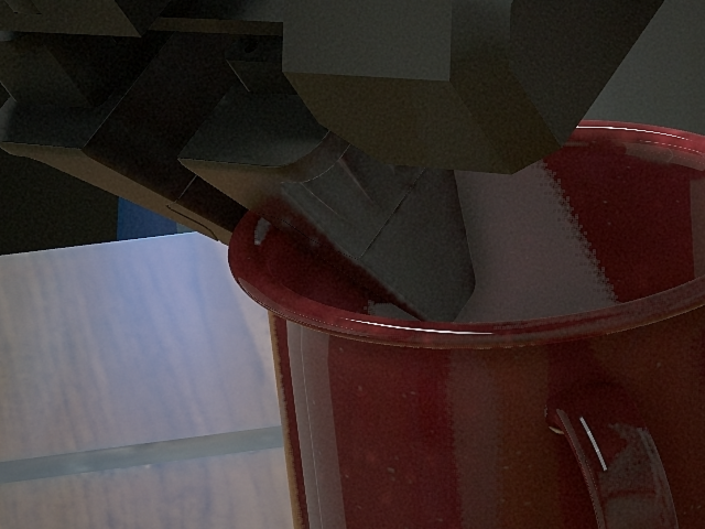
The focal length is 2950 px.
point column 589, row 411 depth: 43.5 centimeters
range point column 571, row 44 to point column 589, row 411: 6.1 centimeters
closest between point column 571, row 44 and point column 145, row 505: point column 571, row 44
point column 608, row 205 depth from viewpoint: 51.4 centimeters
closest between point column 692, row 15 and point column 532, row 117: point column 532, row 117
